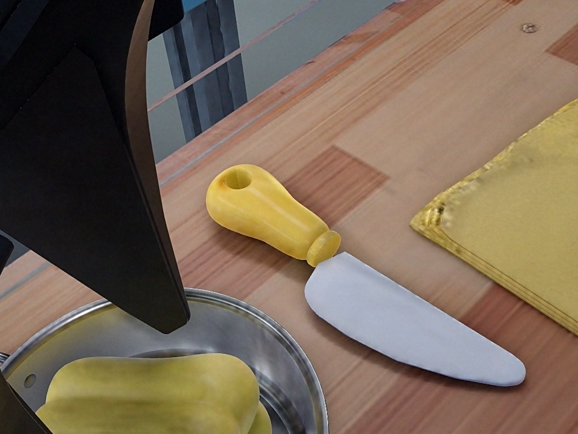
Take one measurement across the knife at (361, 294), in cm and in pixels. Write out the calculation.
Physical size ~ 11.7 cm
Opposite edges: (211, 182), (478, 382)
Size in the image = sqrt((478 - 211)**2 + (382 - 182)**2) = 334 px
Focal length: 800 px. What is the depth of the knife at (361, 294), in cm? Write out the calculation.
Depth = focal length * physical size / size in the image = 800 * 11.7 / 334 = 28.0 cm
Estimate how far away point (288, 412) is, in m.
0.244
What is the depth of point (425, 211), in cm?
29.7
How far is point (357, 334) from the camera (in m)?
0.258
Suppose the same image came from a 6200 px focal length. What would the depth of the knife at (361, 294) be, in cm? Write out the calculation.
Depth = focal length * physical size / size in the image = 6200 * 11.7 / 334 = 217.2 cm
